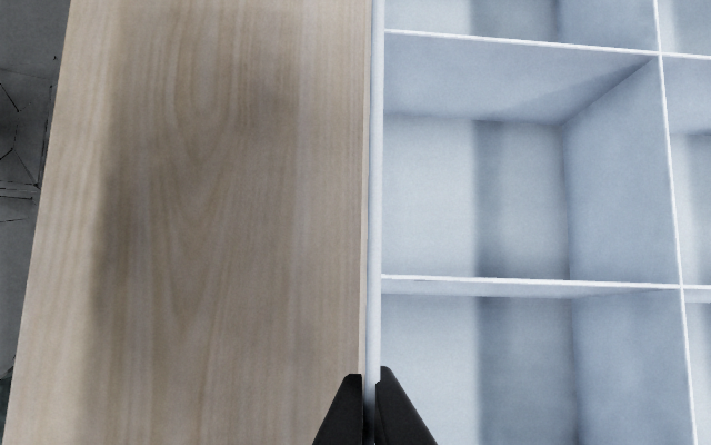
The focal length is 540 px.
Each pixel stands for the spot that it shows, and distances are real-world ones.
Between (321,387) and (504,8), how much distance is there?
182 mm

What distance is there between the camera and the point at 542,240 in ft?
0.601

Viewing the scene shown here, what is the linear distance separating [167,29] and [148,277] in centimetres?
11.9

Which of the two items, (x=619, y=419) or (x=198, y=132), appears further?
(x=198, y=132)

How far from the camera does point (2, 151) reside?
0.530 meters

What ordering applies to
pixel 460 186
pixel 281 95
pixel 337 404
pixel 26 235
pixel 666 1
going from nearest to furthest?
pixel 337 404 → pixel 460 186 → pixel 666 1 → pixel 281 95 → pixel 26 235

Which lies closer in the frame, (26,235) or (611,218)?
(611,218)

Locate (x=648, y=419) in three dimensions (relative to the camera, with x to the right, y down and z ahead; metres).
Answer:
(0.076, 0.051, 0.139)

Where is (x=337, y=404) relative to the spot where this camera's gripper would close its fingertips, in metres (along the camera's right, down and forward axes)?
(-0.005, -0.004, -0.018)

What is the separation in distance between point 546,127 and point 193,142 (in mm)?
157

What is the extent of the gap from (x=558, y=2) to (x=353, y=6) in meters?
0.135

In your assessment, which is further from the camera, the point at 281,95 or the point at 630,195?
the point at 281,95

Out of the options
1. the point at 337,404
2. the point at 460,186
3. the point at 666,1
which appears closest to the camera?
the point at 337,404

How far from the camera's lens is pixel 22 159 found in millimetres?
536

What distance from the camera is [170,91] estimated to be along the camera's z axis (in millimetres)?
253

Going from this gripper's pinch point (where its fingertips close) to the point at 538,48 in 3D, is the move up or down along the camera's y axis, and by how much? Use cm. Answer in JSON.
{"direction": "up", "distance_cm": 8.0}

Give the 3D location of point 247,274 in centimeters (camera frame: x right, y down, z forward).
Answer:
(-5.1, 2.4, 25.1)

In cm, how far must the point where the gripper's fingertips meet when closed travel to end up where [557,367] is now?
9.2

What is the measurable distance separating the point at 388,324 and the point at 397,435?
3.75 inches

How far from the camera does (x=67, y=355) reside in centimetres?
21.6

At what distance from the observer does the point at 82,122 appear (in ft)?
0.771

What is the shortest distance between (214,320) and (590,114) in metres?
0.174

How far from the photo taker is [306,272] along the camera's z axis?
26.2 centimetres

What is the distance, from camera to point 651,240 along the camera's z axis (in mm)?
141

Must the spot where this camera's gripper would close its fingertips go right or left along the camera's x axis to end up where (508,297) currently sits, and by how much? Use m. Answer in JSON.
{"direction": "right", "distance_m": 0.049}

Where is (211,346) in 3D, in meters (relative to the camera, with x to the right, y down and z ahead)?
(-0.064, 0.055, 0.238)

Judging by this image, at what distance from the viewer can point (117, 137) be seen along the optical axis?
24.0cm
